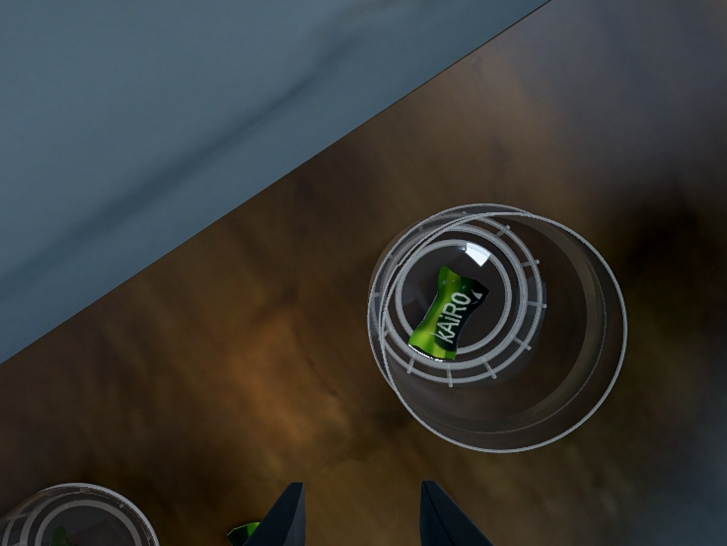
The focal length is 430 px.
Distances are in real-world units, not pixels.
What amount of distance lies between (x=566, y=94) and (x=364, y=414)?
197mm

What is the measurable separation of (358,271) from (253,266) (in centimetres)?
5.6

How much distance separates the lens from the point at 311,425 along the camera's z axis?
237mm

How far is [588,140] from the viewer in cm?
22.1

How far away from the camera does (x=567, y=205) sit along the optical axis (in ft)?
0.736

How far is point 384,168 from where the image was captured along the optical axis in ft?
0.735

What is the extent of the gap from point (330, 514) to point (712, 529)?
21.2 centimetres

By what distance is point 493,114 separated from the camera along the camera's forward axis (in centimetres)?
22.1

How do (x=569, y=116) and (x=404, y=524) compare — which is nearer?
(x=569, y=116)

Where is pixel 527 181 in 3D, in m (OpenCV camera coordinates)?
(0.085, -0.048, 0.224)

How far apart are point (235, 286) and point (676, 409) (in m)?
0.247

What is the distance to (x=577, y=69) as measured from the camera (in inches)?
8.60

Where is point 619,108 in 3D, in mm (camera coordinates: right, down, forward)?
(130, -84, 220)

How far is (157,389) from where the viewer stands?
236 millimetres

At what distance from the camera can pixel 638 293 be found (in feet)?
0.748
